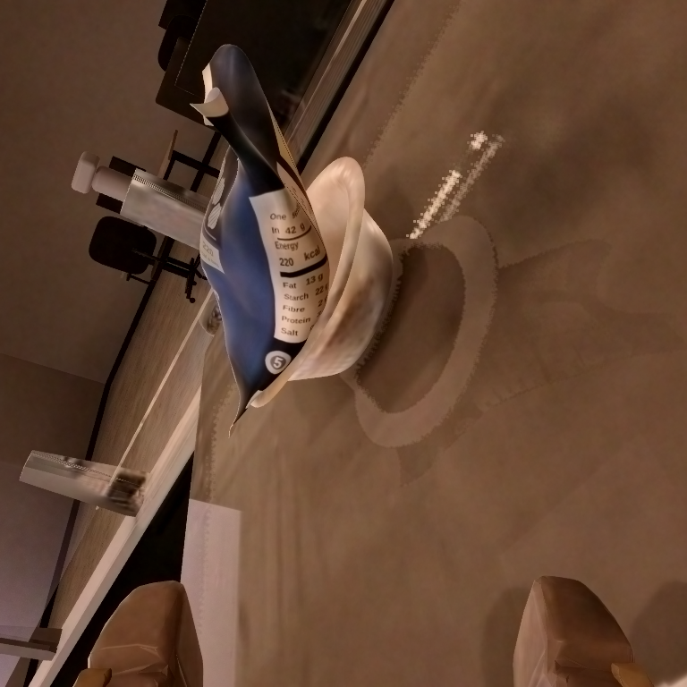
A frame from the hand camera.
Estimate the camera's range to pixel column 212, row 263.

0.31 m

Distance, the blue chip bag at pixel column 268, row 247 to pixel column 299, row 190?

0.04 m

Which of the blue chip bag at pixel column 268, row 247 and pixel column 580, row 682 is the camera farther from?

the blue chip bag at pixel column 268, row 247

